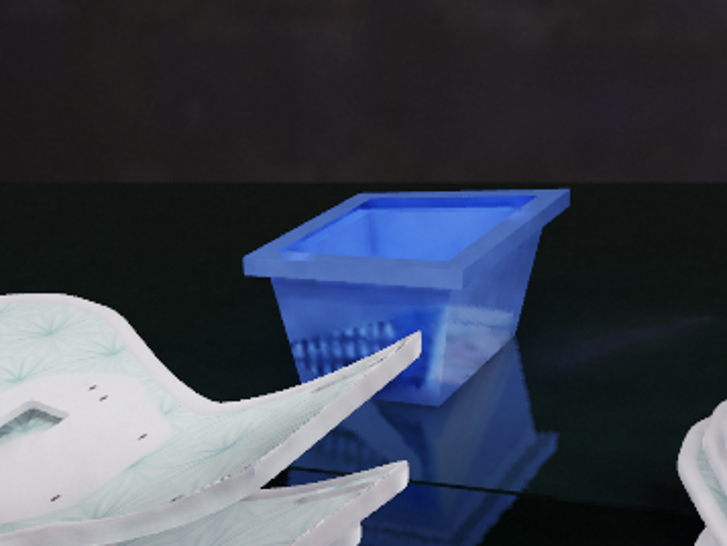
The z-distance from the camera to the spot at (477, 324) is 27.4 in.
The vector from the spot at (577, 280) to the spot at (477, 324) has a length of 8.1 in.
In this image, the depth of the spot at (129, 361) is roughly 14.3 in.
